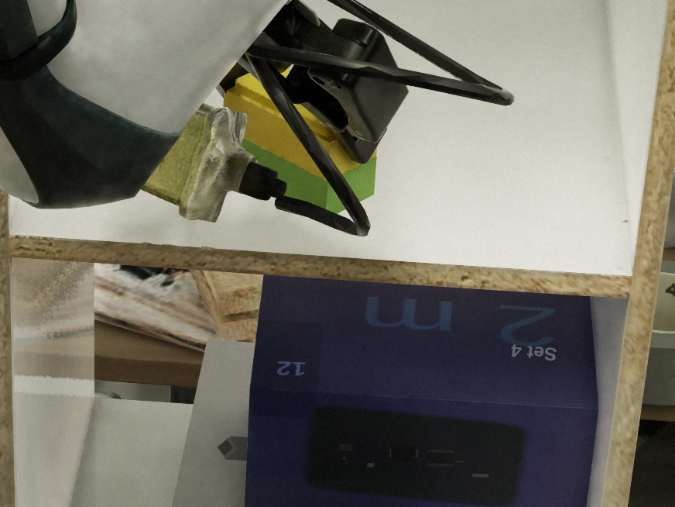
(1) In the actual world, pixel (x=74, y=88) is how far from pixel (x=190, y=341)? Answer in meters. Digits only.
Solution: 0.99
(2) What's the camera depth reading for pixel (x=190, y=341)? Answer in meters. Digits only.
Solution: 1.77
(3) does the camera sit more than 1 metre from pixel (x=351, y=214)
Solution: no
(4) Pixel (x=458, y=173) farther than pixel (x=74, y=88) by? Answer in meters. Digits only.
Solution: 0.46
